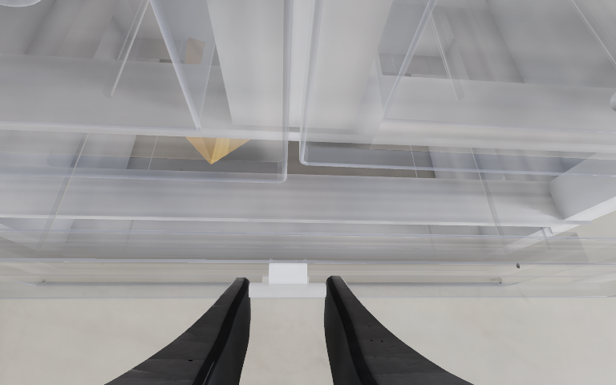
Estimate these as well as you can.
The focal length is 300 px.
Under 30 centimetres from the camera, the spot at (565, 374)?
yes
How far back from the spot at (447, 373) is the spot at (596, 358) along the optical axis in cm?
15 centimetres
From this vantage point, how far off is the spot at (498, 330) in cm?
22 centimetres
